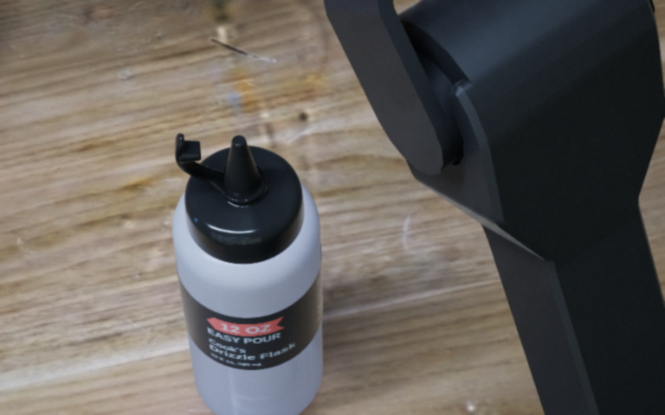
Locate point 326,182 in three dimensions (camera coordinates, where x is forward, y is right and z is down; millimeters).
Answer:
(938, -3, -13)

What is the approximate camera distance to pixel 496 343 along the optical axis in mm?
889

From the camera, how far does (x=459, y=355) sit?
0.89 m

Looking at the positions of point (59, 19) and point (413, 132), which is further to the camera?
point (59, 19)

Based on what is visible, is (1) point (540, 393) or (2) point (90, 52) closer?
(1) point (540, 393)

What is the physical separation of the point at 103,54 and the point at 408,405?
25.9cm

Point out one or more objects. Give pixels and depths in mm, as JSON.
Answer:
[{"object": "bottle", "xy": [262, 358], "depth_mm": 801}]

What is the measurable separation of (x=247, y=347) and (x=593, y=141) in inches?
10.97

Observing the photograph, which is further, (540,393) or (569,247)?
(540,393)

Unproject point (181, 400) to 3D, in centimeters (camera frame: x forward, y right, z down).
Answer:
(87.3, -7.1, 9.1)

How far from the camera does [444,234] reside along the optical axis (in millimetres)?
921

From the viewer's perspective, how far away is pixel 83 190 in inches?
36.85

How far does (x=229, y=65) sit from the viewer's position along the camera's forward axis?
38.46 inches

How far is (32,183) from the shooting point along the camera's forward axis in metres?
0.94

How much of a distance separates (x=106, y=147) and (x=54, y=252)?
0.216ft

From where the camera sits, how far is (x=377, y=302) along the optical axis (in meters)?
0.90

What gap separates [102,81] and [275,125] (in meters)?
0.10

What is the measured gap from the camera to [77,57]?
0.98 meters
